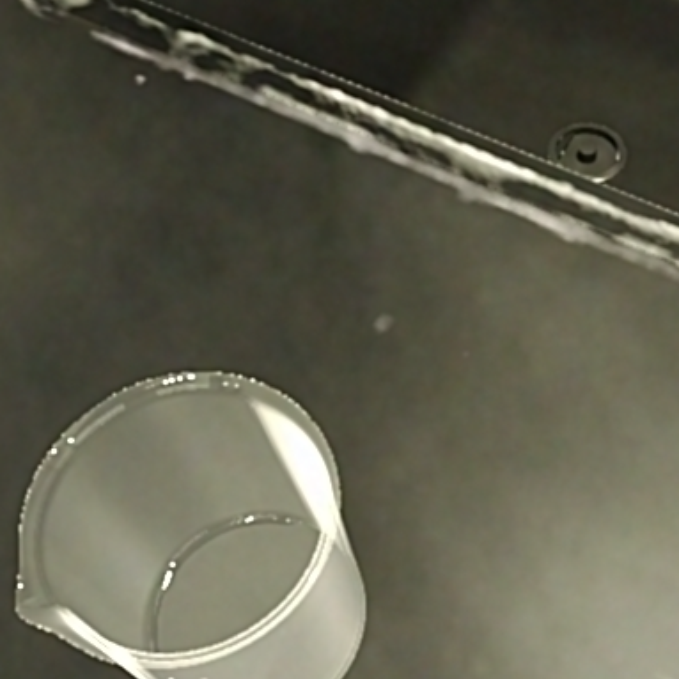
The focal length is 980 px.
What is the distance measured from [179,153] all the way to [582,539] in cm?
23.6

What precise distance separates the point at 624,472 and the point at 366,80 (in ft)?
1.60

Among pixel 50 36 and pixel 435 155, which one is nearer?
pixel 435 155

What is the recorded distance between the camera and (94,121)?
44.6cm

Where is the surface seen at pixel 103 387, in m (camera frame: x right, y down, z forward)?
(-0.085, 0.018, 0.370)

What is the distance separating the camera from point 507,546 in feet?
1.03

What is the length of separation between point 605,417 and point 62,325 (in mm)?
207

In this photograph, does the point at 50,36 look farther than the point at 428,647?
Yes

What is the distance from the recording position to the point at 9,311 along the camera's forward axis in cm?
39.5

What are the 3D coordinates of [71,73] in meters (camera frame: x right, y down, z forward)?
(-0.117, -0.117, 0.464)

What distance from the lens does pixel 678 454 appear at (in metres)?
0.33

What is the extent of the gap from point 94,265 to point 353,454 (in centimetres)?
13.6

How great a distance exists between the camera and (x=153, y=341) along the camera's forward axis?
0.38 m

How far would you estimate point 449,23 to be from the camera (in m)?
0.82

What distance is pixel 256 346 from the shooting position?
372 mm

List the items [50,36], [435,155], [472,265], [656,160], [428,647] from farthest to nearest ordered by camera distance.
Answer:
1. [656,160]
2. [50,36]
3. [435,155]
4. [472,265]
5. [428,647]

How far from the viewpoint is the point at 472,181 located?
40.3cm
